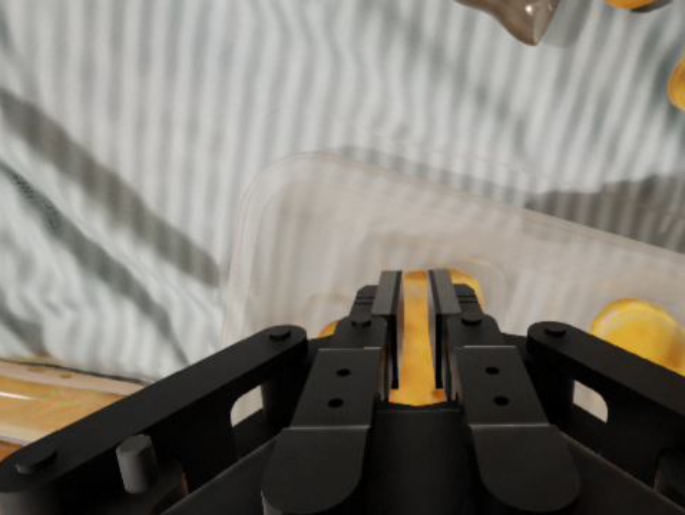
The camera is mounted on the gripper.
How much should the claw move across and up or down to aim at the spot at 219,326?
Needs 10.9 centimetres left and 5.8 centimetres down to point at the spot at 219,326.
Is the spot at 257,55 right of the gripper or left of it?
The answer is left.
Forward gap along the gripper's pointing direction between gripper tips and the spot at 257,55?
Still 9.1 centimetres.
How far do the arm's fingertips sit from the spot at 366,33?
About 12.1 centimetres.
vertical gripper-frame offset to the spot at 257,55?
About 8.1 centimetres up.
Quick check: fingertips to the spot at 219,326, along the approach axis, how far?
10.3 centimetres or so.
